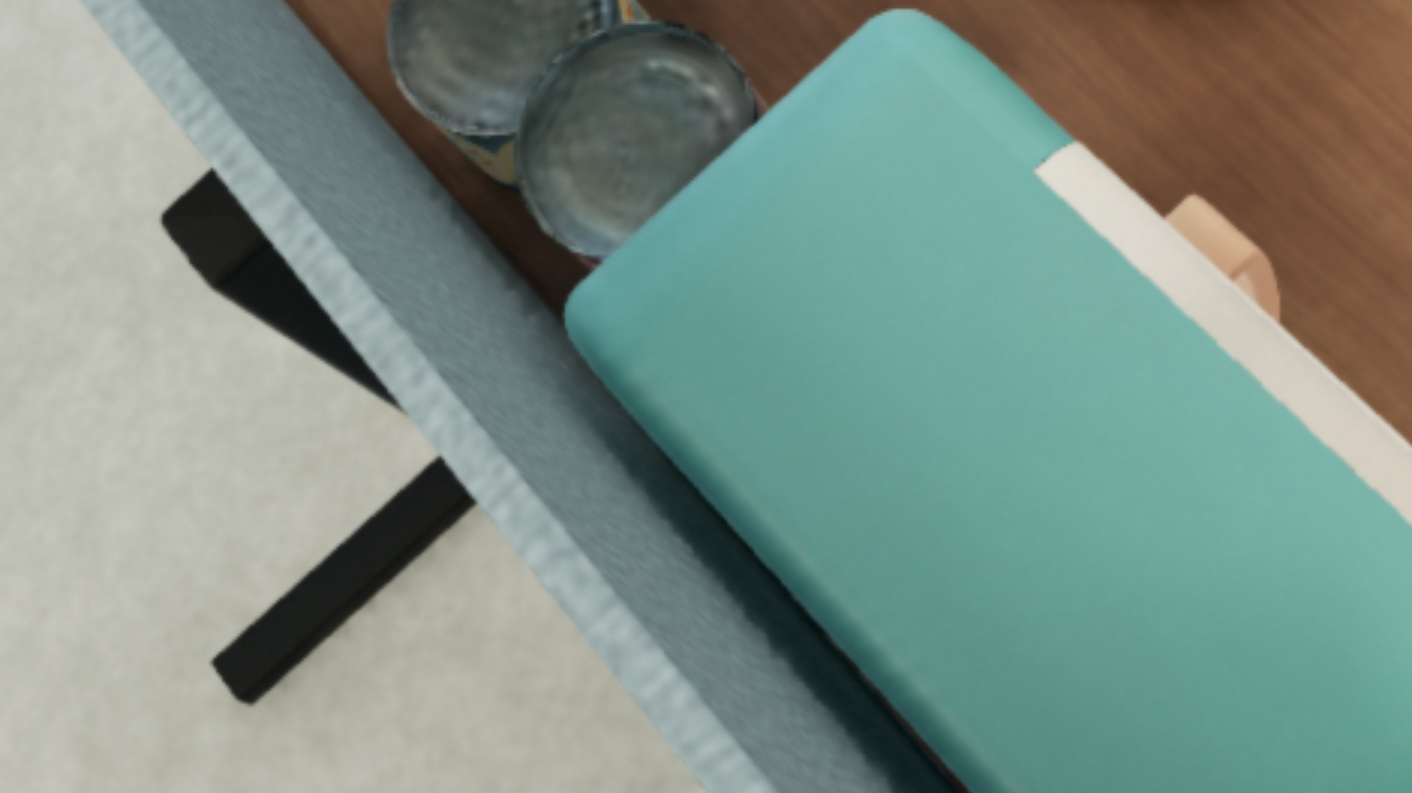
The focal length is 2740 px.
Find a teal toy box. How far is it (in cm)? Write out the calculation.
Location: (1197, 644)
Opposite edges: (913, 727), (1315, 359)
Size in the image = √((1315 − 913)² + (727 − 359)²) = 545 px
Real size ≈ 10.6 cm
Distance = focal length × real size / size in the image = 2740 × 10.6 / 545 = 53.3 cm
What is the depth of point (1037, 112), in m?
0.573
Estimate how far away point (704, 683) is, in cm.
43.0
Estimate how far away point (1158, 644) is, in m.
0.524
